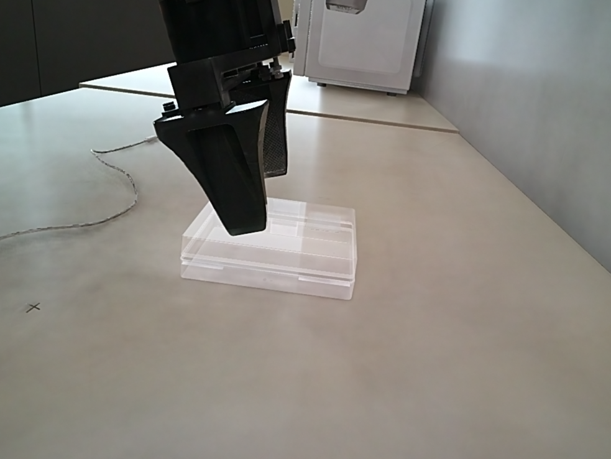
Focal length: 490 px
sensor-to-clear case at (277,259) distance: 29.4 centimeters
the thin braided cable at (150,139) camera range: 59.4 centimeters
front-most of the surface at (188,64), the surface at (410,181): the surface at (188,64)
camera-to-surface at (562,429) distance: 21.9 centimeters
the surface at (160,93) compared to the surface at (327,15), nearer: the surface at (160,93)
depth to the surface at (298,69): 123.1 centimeters
